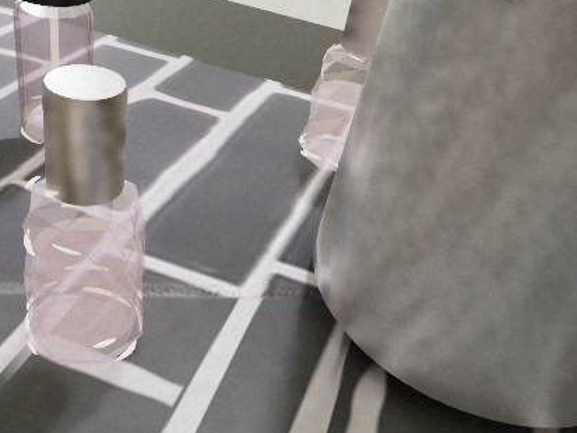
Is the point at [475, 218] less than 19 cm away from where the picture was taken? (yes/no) yes
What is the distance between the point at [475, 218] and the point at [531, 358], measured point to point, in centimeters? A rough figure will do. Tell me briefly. It comes to 3 cm.
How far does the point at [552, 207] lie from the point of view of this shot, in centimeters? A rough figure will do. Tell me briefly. That's 11 cm.
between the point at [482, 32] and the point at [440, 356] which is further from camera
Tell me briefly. The point at [440, 356] is the more distant one.
